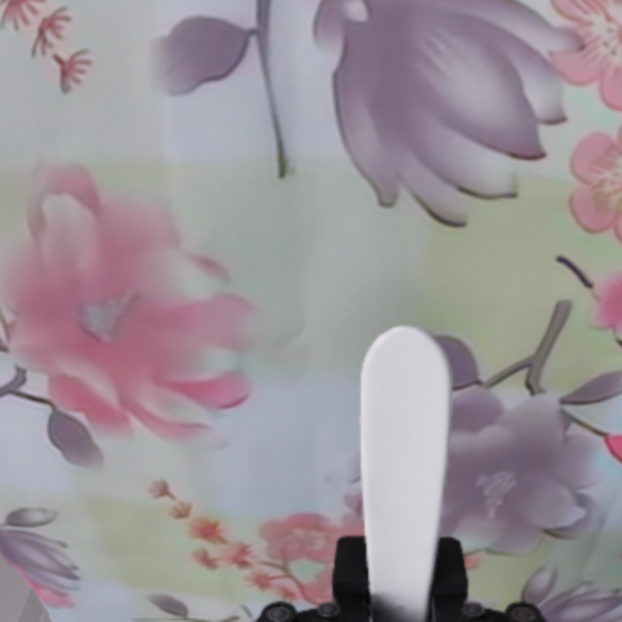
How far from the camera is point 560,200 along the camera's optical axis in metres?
0.122

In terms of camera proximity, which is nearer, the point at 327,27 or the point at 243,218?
the point at 327,27

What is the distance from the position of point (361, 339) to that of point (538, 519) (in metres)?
0.093

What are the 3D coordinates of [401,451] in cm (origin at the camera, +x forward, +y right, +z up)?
(10.4, 1.7, -2.6)

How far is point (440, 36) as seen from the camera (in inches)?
4.28

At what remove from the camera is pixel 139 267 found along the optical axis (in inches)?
5.70

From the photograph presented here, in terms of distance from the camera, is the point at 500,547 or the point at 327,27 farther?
the point at 500,547

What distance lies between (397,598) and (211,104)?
11.5 centimetres

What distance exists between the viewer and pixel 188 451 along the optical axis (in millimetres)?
176

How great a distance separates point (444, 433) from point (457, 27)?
0.081 metres

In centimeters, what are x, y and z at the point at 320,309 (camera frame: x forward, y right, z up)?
(14.5, 0.2, 0.0)

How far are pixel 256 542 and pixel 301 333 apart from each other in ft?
0.299

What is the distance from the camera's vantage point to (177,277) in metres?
0.145

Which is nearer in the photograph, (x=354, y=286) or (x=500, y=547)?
(x=354, y=286)

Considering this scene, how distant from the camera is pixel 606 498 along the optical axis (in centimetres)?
16.7

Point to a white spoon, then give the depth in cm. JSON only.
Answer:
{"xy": [401, 502], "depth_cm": 10.7}

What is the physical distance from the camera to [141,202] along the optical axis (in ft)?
0.444

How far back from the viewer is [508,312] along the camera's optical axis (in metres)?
0.138
